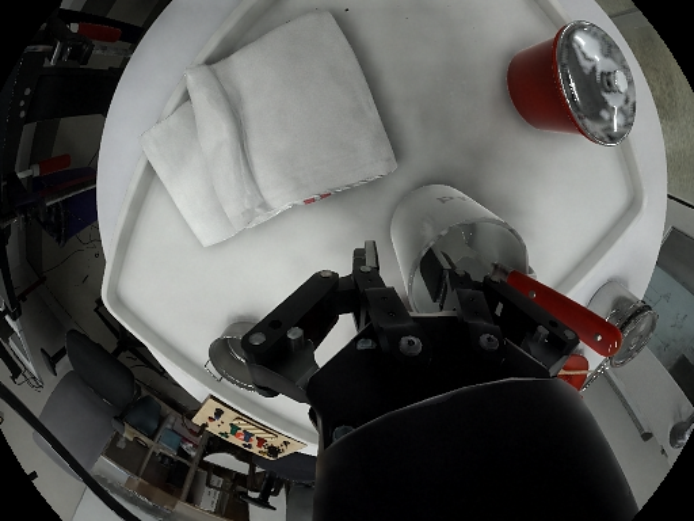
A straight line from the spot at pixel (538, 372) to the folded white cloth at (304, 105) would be 207 millimeters long.
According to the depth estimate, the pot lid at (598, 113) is 97 millimeters from the camera.
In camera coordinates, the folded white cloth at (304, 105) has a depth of 170 millimeters.
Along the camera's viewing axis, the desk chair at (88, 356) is 880 millimeters out.
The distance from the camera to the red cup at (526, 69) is 131 millimeters.
